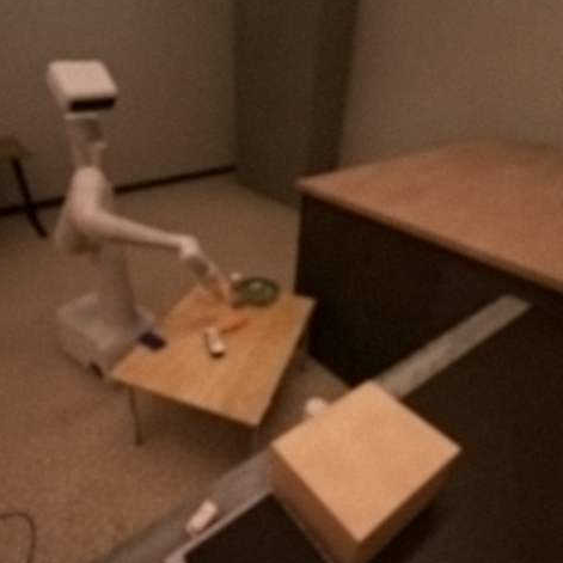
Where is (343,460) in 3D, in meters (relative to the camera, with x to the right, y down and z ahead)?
(0.090, 0.268, 0.555)

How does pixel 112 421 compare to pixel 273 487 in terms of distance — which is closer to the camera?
pixel 273 487

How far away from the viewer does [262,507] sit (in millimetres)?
559

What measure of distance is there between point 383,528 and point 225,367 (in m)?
1.003

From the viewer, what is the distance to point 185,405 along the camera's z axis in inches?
71.89

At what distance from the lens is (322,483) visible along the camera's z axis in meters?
0.520

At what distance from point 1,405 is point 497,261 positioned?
87.00 inches

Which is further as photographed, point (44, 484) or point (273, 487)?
point (44, 484)

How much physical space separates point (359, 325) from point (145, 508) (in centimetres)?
120.0

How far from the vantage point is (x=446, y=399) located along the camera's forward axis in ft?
2.852

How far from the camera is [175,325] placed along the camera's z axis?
1.654 metres

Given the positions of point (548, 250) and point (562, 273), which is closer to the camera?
point (562, 273)

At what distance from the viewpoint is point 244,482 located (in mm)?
657

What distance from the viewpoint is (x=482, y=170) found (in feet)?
6.892

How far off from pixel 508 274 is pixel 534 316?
151mm

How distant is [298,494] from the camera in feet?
1.804

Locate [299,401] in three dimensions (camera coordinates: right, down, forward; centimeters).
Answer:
(8.5, 61.4, 190.8)
